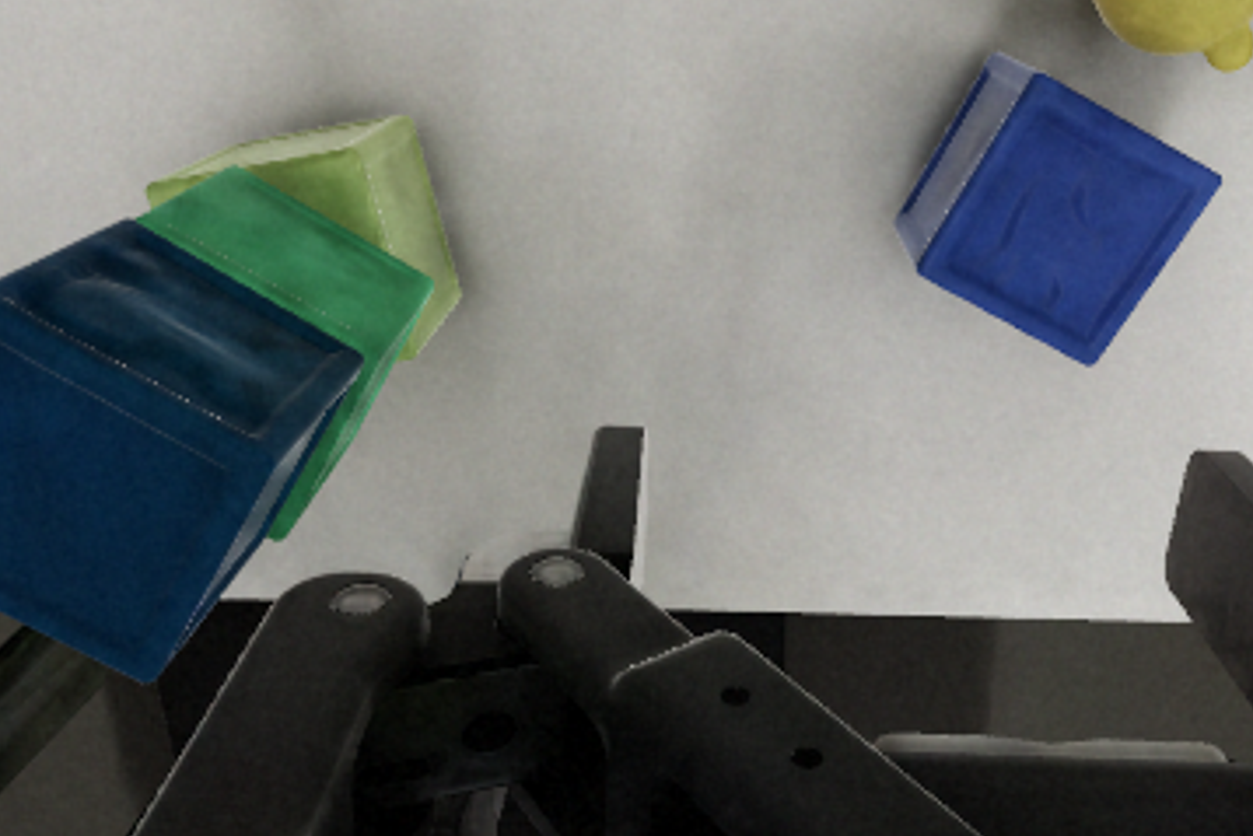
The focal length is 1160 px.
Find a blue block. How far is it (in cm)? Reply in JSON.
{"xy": [1062, 222], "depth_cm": 28.1}
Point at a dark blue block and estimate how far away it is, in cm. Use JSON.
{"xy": [33, 505], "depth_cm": 20.1}
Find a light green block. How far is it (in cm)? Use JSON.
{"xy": [306, 166], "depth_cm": 27.7}
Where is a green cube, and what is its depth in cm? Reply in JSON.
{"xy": [271, 239], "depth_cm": 25.7}
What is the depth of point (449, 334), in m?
0.351
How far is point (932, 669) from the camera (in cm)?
112.4
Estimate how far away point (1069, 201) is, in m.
0.279
